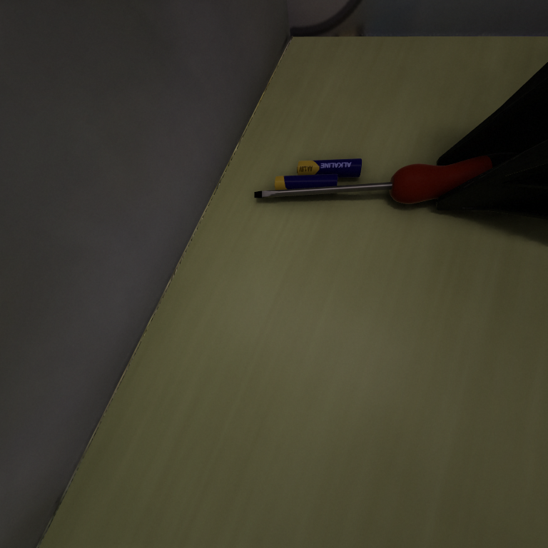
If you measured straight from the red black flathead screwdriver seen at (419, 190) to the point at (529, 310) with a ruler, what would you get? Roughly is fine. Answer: Approximately 0.10 meters.
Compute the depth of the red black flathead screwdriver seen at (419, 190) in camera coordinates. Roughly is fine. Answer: Approximately 0.15 meters.
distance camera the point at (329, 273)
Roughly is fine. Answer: Approximately 0.16 meters.
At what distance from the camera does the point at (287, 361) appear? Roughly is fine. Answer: Approximately 0.15 meters.
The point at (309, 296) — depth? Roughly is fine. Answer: Approximately 0.16 meters.
